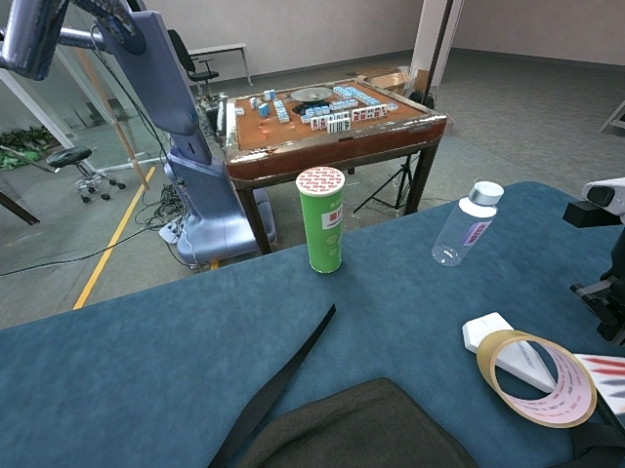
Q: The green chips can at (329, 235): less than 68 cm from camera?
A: Yep.
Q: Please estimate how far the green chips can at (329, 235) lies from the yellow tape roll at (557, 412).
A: Approximately 34.1 cm.
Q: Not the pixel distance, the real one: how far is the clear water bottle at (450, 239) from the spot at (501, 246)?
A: Approximately 17.4 cm.
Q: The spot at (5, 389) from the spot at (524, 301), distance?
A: Approximately 86.6 cm.
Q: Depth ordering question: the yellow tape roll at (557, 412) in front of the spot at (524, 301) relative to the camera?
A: Yep.
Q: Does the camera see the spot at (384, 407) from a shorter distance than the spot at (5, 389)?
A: Yep.
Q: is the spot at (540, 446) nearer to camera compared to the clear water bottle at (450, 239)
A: Yep.
